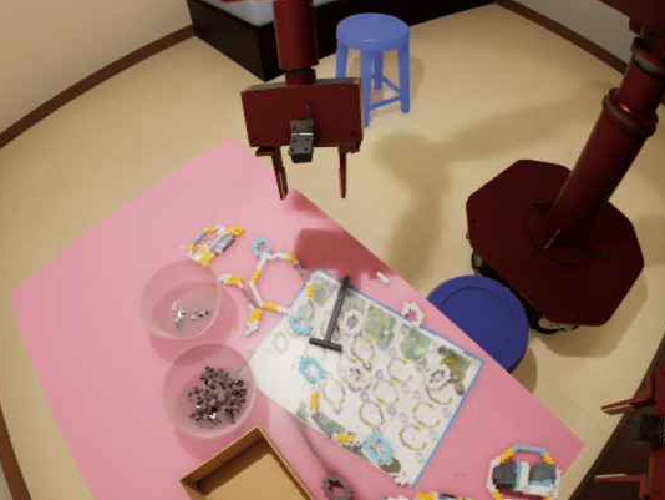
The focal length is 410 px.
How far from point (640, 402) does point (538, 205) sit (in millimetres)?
927

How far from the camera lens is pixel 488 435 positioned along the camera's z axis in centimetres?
50.5

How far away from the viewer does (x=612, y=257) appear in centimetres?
106.7

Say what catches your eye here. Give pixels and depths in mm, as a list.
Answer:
- clear bowl [204, 294]: 649 mm
- blue stool [364, 30]: 1485 mm
- dark grey hammer [330, 329]: 599 mm
- translucent round bowl [189, 372]: 553 mm
- instruction manual sheet [399, 385]: 555 mm

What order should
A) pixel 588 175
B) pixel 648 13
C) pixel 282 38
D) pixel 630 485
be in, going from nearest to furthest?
pixel 282 38 < pixel 648 13 < pixel 630 485 < pixel 588 175

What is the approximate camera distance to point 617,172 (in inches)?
32.17

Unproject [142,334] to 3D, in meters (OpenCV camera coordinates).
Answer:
(-0.313, 0.136, 0.615)

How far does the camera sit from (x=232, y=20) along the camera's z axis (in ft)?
6.168

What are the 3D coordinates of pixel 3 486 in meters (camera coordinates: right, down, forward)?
(-1.029, 0.711, 0.826)

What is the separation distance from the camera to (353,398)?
547 millimetres

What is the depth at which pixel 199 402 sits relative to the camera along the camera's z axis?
0.529 metres

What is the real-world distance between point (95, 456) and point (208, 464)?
0.213 meters

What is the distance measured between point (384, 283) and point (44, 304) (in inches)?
25.28

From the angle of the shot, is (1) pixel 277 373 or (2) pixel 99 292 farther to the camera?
(2) pixel 99 292

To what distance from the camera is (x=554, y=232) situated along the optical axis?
3.531ft

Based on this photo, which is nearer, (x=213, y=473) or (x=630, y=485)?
(x=213, y=473)

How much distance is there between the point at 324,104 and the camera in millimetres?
459

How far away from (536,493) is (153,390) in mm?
573
